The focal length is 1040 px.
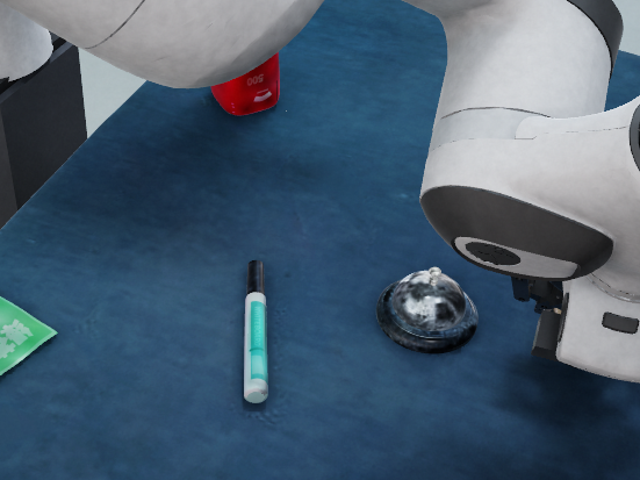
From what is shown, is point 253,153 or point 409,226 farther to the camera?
point 253,153

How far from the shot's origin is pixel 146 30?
1.443 ft

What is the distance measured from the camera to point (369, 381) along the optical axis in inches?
32.12

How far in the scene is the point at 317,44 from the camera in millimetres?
1178

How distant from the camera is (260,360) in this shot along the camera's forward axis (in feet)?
2.630

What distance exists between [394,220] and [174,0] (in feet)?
1.809

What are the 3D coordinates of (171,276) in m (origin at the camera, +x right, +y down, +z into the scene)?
(-0.127, 0.031, 0.888)

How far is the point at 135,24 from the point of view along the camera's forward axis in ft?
1.433

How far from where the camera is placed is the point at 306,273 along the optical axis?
901 millimetres

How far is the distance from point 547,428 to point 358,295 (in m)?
0.193

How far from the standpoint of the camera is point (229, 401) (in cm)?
79.2

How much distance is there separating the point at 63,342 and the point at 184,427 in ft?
0.425

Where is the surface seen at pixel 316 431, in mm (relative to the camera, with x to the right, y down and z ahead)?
(-3, 143, 777)

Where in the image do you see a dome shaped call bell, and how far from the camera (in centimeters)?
[429,319], 83.6 centimeters

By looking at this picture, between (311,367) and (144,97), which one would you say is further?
(144,97)

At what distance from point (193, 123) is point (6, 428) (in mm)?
401

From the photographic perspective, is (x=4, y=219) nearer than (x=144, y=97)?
No

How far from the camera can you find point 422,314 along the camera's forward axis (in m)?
0.837
